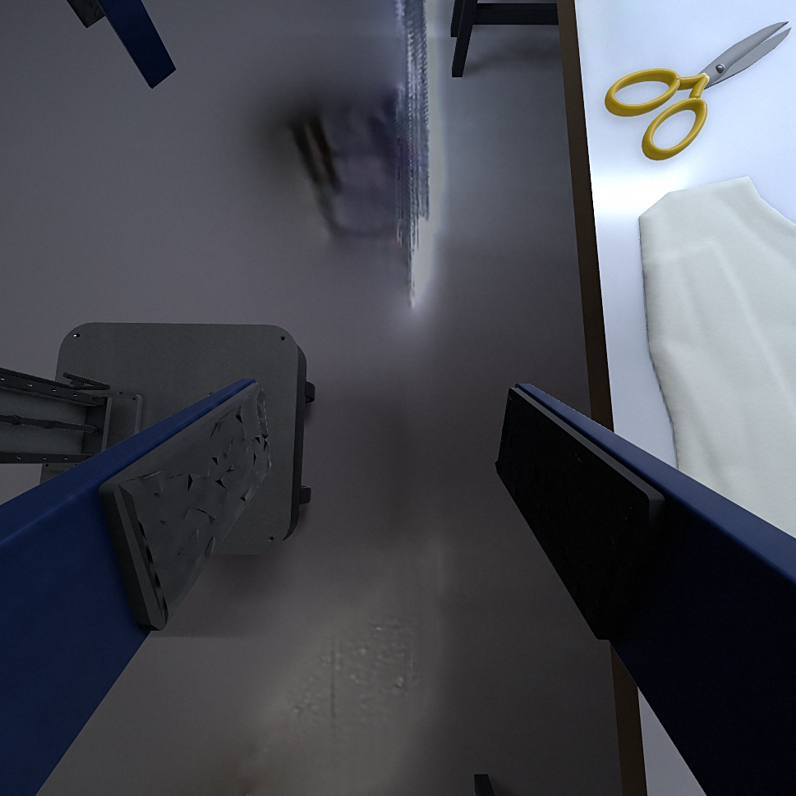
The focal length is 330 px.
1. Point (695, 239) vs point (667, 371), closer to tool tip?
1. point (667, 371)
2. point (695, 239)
1
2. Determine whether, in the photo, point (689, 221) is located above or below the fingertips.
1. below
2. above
2
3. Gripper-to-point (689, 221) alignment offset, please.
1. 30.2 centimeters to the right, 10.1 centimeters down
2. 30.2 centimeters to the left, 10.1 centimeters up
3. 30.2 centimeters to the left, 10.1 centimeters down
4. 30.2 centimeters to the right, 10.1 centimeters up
4
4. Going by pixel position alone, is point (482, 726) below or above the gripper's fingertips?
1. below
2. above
1
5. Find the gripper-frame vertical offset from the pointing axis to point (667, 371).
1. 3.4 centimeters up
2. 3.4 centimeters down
2
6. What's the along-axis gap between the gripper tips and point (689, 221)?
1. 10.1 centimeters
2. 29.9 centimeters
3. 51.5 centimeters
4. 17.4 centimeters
2
